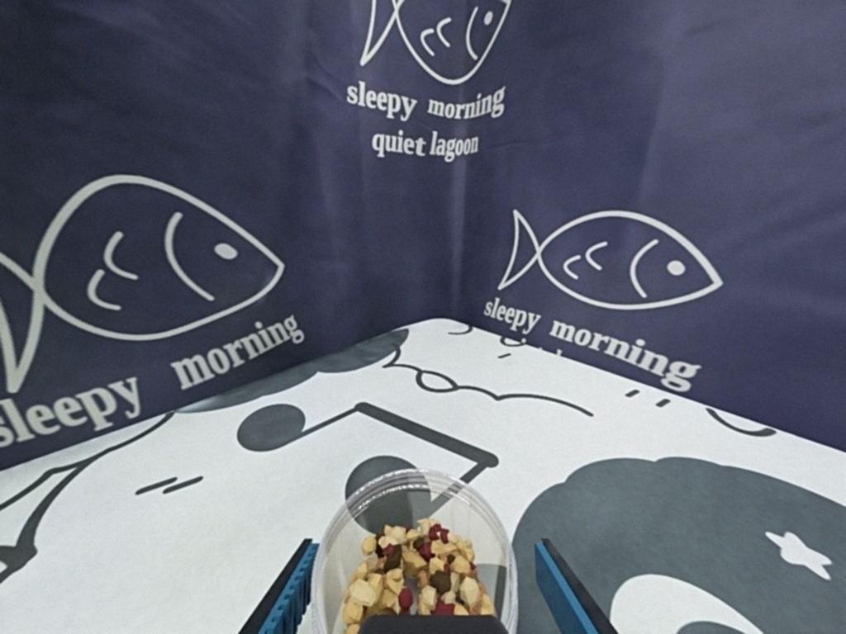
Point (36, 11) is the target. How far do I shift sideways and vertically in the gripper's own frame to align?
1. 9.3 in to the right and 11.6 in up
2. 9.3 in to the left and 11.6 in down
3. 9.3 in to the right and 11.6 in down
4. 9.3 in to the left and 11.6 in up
4. 9.3 in to the left and 11.6 in up

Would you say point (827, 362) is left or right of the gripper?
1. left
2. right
2. right

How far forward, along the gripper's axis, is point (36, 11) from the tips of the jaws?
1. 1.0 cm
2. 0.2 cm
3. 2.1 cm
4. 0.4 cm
3. 2.1 cm

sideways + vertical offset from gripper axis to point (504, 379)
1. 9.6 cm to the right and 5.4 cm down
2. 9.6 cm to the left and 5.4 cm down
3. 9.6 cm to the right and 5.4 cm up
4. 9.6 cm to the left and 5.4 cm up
3. 9.6 cm to the right and 5.4 cm up

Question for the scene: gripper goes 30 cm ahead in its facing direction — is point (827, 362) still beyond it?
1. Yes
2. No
2. No

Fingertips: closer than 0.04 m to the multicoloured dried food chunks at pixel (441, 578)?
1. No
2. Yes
2. Yes

